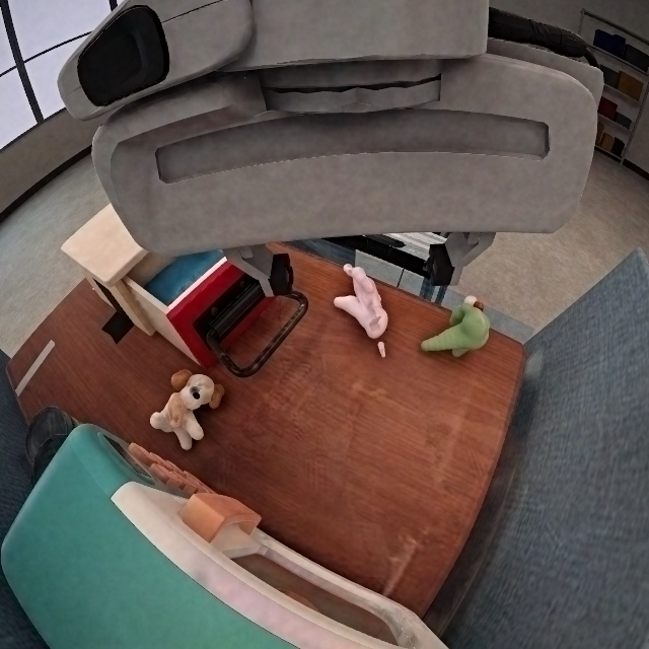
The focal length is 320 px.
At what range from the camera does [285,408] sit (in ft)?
0.90

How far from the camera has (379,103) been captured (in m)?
0.07

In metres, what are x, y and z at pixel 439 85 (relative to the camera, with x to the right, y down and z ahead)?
(0.034, -0.071, 0.072)

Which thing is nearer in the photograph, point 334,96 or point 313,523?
point 334,96

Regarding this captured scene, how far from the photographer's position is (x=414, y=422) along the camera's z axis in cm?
26.0

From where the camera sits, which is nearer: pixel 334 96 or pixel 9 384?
pixel 334 96

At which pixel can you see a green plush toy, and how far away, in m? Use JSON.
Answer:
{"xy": [467, 330], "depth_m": 0.260}

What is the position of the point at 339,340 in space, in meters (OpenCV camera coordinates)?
(0.014, 0.015, 0.313)

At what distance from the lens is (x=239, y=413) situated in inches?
10.66

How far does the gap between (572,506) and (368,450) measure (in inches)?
6.79

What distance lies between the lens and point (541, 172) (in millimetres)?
92

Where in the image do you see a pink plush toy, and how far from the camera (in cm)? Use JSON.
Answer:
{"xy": [364, 312], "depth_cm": 30.8}

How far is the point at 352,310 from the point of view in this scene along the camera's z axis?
0.32 metres

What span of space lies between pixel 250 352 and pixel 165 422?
0.11m

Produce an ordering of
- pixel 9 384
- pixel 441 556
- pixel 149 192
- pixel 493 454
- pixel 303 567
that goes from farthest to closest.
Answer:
pixel 9 384
pixel 493 454
pixel 441 556
pixel 303 567
pixel 149 192

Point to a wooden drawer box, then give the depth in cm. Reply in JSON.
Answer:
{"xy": [98, 258], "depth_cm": 26.0}

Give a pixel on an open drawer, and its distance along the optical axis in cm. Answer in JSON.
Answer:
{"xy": [216, 326], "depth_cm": 26.8}

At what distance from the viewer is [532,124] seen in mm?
78

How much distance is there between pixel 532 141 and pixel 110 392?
0.39 m

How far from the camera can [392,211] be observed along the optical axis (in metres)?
0.11

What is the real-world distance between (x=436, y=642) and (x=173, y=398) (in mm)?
252
